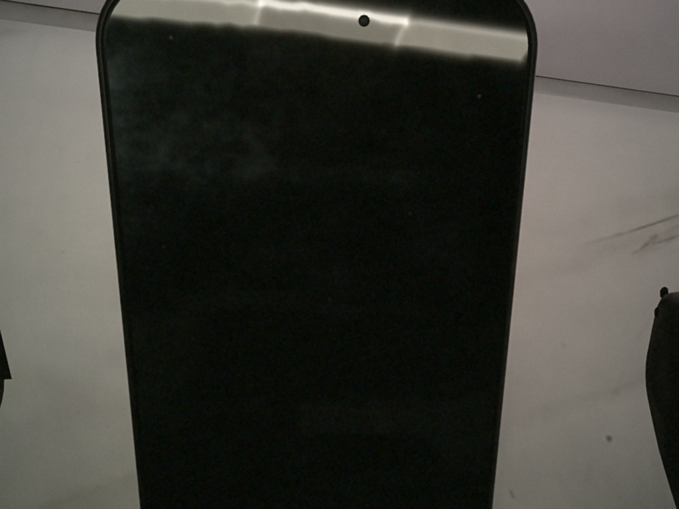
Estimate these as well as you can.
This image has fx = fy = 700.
I want to know how far point (254, 297) is from the camera.
Answer:
approx. 12.4 centimetres
Estimate how far from the lens point (520, 59) is.
Answer:
approx. 11.2 centimetres
From where the camera stands, is point (97, 491) or point (18, 155) closer?
Answer:
point (97, 491)
How much distance separates the camera from point (415, 263)?
Answer:
approx. 12.3 centimetres
Depth of point (14, 101) from the viewer?
Answer:
approx. 31.5 centimetres
Estimate the distance between the camera and point (607, 18).
Answer:
approx. 30.4 centimetres
Please estimate how far point (415, 263) lies from point (254, 297).
Answer:
approx. 2.9 centimetres
What's the 3D distance point (18, 155) to point (14, 101)?
Answer:
approx. 3.2 centimetres
